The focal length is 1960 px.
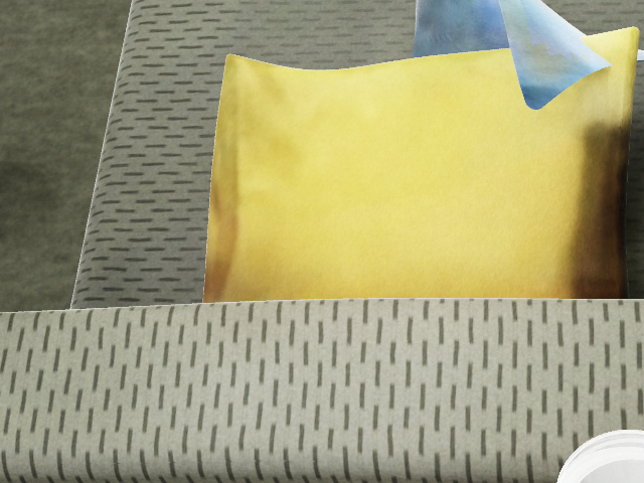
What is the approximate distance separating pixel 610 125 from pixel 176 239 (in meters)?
0.351

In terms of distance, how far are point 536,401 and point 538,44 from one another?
0.817ft

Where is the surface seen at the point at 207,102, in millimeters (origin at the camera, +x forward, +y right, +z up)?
(1514, -88, 107)

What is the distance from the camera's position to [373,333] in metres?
1.149

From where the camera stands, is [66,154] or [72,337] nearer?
[72,337]

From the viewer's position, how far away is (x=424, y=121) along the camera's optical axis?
1.281 meters

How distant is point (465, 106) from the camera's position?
1.276 metres

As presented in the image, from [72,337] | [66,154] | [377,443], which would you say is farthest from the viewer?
[66,154]

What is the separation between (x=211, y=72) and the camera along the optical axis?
153.0 cm

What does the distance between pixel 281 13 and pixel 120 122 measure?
0.155 m

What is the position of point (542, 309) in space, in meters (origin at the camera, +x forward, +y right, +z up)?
(1.132, 0.127, -0.039)

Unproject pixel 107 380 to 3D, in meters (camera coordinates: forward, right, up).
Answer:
(1.183, -0.129, -0.084)

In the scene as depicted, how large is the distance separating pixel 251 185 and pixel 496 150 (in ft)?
0.561

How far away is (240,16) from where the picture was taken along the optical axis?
155.8cm

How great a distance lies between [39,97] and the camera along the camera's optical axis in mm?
2185

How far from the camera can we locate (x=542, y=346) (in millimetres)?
1118

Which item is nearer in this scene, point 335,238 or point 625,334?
point 625,334

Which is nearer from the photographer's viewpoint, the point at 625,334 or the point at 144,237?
the point at 625,334

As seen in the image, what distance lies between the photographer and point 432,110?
4.205 ft

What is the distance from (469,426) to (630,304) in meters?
0.118

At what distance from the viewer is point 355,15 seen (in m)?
1.533

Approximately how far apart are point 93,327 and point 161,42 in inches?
16.19

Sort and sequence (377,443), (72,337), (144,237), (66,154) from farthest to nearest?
(66,154), (144,237), (72,337), (377,443)
